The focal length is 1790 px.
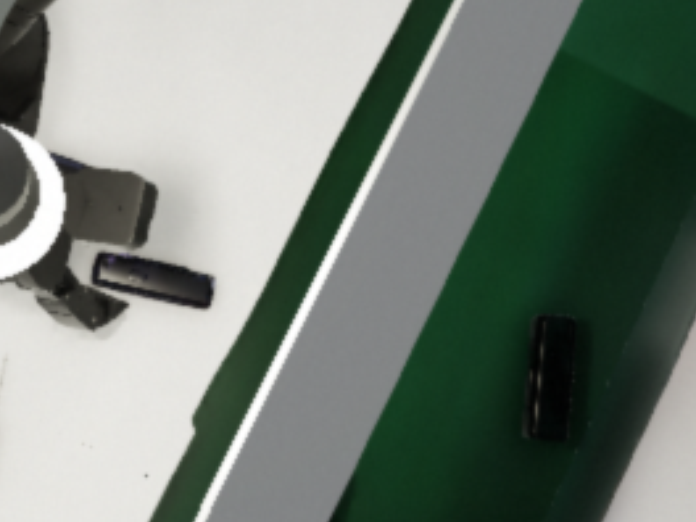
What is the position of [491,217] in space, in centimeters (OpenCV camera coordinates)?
(11.2, -3.4, 142.3)

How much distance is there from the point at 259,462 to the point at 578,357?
960mm

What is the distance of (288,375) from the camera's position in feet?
1.598

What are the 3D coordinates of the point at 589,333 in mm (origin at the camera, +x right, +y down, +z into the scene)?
(188, 57, 1424)

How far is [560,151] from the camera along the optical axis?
4.720 feet

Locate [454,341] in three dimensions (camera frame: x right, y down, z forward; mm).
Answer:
(82, 62, 1407)

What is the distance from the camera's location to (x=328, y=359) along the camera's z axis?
19.26 inches

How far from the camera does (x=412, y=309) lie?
0.495m

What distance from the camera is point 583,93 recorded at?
1.447 meters

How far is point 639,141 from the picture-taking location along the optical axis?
1450mm

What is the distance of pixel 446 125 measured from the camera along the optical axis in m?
0.502

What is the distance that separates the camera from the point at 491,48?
0.507m

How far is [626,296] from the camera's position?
143.3cm
